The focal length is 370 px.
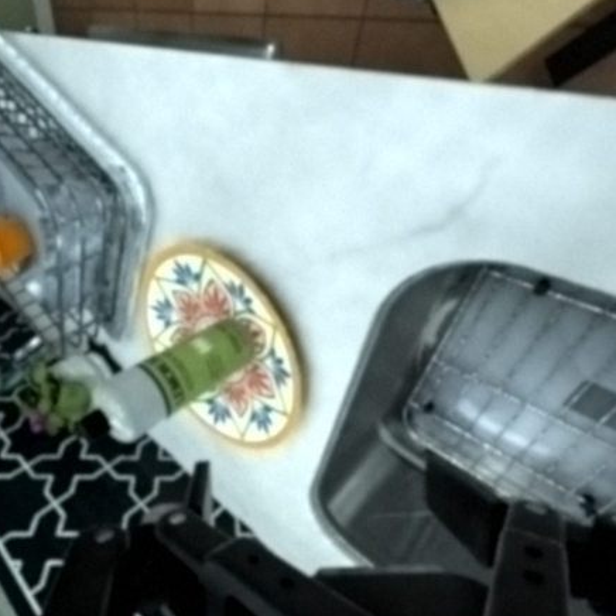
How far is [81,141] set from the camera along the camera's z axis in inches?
18.41

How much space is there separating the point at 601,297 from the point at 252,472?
1.530ft

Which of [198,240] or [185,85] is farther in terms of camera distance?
[198,240]

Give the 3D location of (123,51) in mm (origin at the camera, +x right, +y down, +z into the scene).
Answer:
(-193, -253, 382)

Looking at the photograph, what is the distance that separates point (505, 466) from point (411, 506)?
6.00 inches

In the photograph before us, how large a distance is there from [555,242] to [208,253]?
273mm

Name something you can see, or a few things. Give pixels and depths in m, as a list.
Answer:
- sink grid rack (541, 287): 0.489 m
- dish soap bottle (166, 373): 0.321 m
- potted plant (68, 386): 0.556 m

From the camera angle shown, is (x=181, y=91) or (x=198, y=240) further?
(x=198, y=240)

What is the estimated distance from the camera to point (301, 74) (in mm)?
299

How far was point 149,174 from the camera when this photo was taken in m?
0.42

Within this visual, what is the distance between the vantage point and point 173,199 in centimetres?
41.7

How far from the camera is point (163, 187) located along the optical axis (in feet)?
1.37

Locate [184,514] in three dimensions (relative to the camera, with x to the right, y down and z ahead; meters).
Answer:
(-0.035, 0.058, 0.091)

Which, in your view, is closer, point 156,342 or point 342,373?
point 342,373

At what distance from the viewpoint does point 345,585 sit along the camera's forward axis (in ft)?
0.25

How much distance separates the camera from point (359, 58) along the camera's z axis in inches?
46.25

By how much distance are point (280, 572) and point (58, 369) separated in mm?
714

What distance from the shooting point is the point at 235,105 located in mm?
336
